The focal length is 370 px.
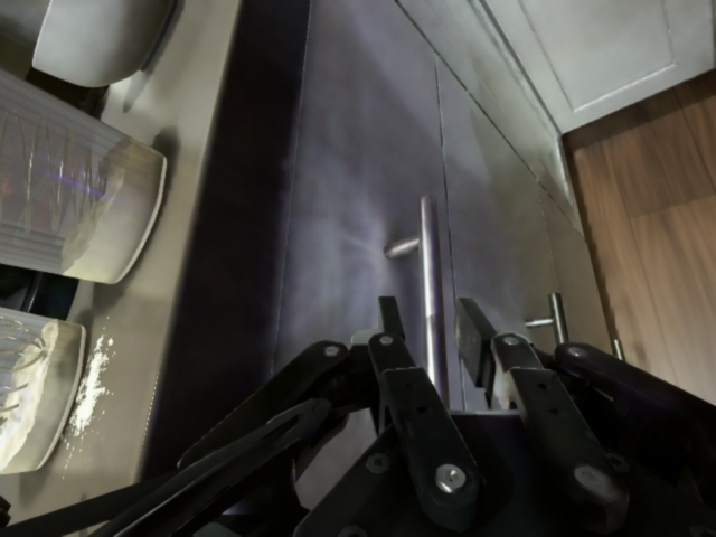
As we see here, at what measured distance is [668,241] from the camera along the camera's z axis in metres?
0.80

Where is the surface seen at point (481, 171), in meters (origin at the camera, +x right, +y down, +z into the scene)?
(0.134, -0.105, 0.402)

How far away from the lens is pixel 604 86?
76.9 centimetres

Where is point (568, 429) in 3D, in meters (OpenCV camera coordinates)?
(0.045, 0.034, 0.079)

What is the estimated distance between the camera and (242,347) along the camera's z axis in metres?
0.13

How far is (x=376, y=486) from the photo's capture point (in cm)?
7.3

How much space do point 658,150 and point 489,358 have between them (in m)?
1.03

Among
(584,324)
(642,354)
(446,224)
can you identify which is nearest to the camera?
(446,224)

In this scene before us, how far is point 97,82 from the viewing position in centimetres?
31.7

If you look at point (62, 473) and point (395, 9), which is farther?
point (395, 9)

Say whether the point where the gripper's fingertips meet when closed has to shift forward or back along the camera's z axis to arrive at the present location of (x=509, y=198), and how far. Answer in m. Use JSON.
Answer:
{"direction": "forward", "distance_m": 0.285}

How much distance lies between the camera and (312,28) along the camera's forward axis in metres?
0.23

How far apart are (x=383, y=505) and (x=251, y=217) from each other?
0.12 meters

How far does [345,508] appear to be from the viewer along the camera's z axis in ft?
0.23

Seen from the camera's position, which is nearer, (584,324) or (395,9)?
(395,9)

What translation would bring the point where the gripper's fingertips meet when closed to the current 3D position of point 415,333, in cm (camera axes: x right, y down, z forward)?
(0.6, 2.0, 6.5)

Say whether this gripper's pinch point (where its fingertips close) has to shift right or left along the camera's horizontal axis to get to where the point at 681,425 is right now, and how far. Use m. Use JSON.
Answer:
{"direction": "right", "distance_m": 0.048}

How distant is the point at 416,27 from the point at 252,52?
0.27m

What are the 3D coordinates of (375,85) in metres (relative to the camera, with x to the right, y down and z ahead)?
(0.013, -0.136, 0.274)

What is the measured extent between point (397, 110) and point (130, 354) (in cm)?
24.8

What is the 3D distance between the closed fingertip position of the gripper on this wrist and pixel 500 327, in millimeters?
196

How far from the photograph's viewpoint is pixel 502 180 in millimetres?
451

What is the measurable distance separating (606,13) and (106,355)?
2.809 feet

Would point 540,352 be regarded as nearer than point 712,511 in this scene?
No

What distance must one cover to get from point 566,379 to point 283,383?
8.5 cm

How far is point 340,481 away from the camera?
0.07 meters

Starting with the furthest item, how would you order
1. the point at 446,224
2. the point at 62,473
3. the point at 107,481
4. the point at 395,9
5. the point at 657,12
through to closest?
the point at 657,12 → the point at 395,9 → the point at 446,224 → the point at 62,473 → the point at 107,481
